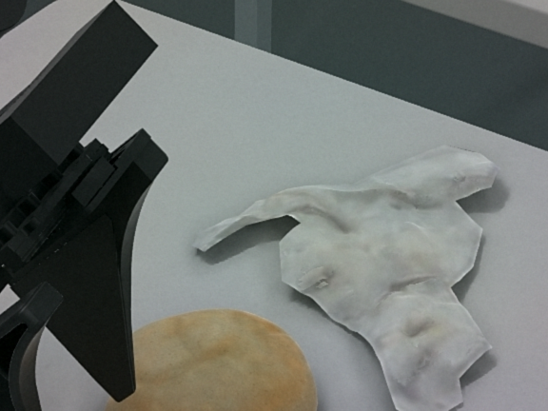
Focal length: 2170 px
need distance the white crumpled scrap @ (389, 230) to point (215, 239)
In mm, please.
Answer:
Best guess: 90 mm.
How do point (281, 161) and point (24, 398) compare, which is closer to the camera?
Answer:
It's point (24, 398).
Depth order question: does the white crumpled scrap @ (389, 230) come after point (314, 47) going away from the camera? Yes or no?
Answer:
no
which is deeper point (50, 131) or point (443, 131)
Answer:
Probably point (443, 131).
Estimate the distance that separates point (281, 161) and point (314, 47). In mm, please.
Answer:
Straight line: 1558 mm.
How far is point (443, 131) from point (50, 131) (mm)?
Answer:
Somewhere around 490 mm.
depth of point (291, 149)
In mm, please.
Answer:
Depth: 1223 mm.
